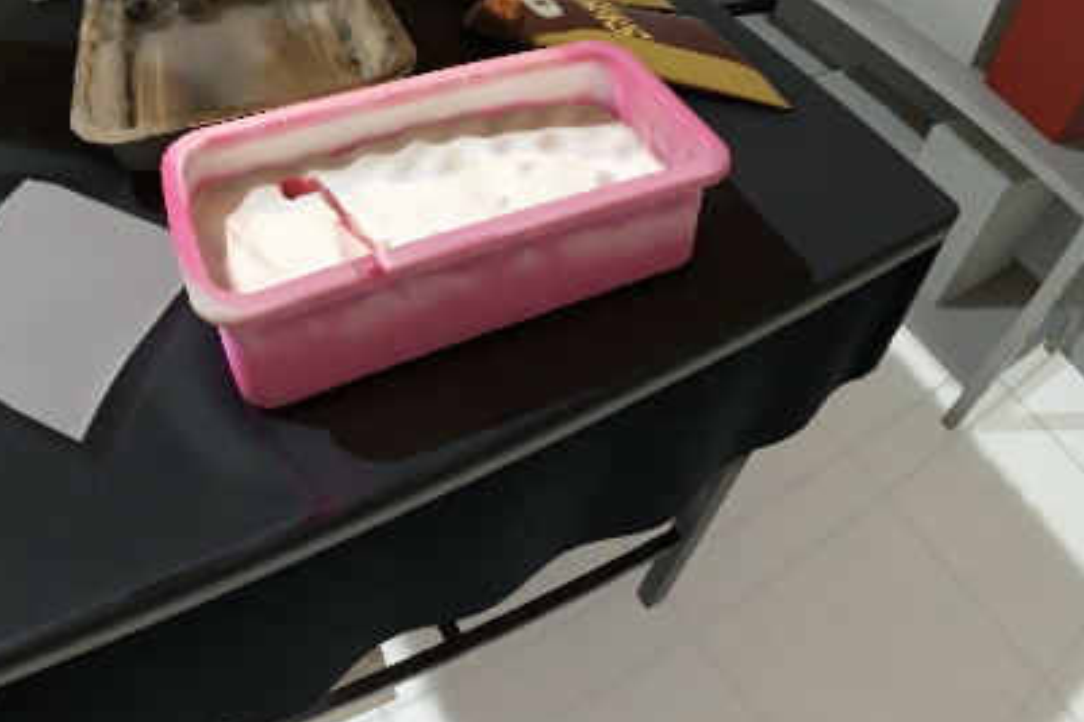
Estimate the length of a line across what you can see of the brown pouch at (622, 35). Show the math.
Physical size ~ 21.9 cm
Endpoints: (481, 0), (756, 69)
Size in the image = sqrt((756 - 481)**2 + (69 - 0)**2) = 284 px
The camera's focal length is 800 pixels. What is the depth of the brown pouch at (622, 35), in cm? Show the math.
Depth = focal length * physical size / size in the image = 800 * 21.9 / 284 = 61.7 cm
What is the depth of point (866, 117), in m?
1.529
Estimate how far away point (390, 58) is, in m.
0.489
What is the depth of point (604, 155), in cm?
45.0
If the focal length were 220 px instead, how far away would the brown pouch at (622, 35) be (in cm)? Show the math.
Depth = focal length * physical size / size in the image = 220 * 21.9 / 284 = 17.0 cm
